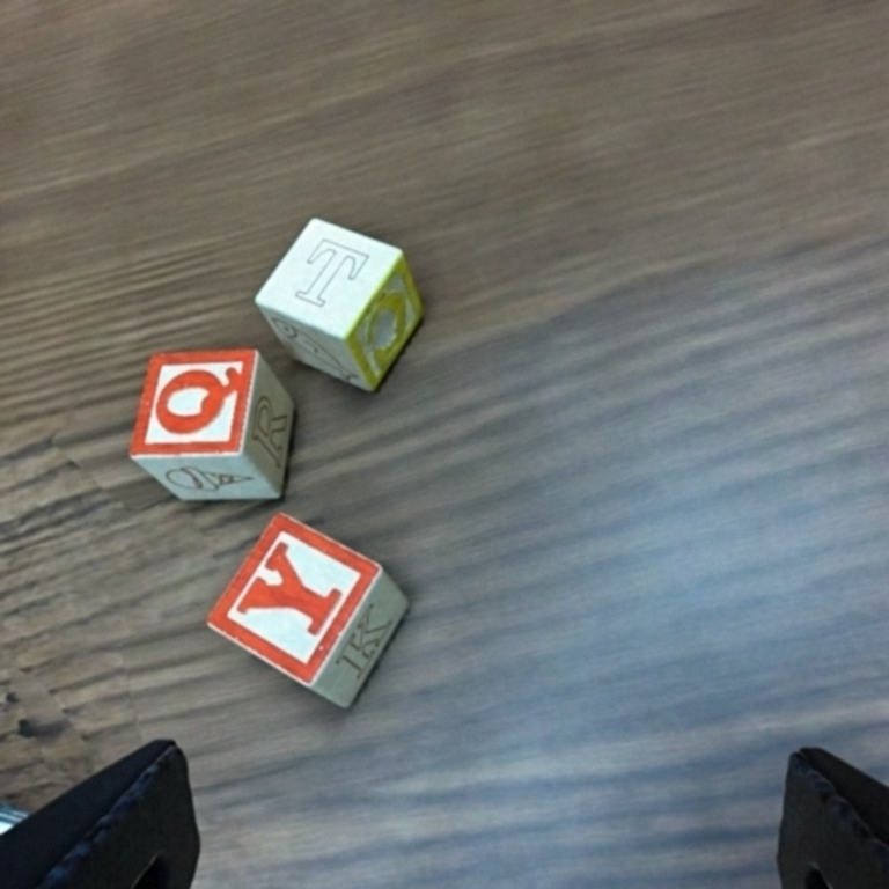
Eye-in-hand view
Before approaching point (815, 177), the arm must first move 91mm to the right and 54mm up.
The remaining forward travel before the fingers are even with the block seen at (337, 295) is 149mm.
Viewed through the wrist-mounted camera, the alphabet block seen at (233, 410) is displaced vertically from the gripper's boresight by 4mm up.
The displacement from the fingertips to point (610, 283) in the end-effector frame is 32mm to the right, 27mm up and 179mm forward.
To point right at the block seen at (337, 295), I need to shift 41mm to the left and 28mm up.
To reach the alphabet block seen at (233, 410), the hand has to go left.
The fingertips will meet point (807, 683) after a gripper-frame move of 71mm to the right, 46mm down and 94mm forward.
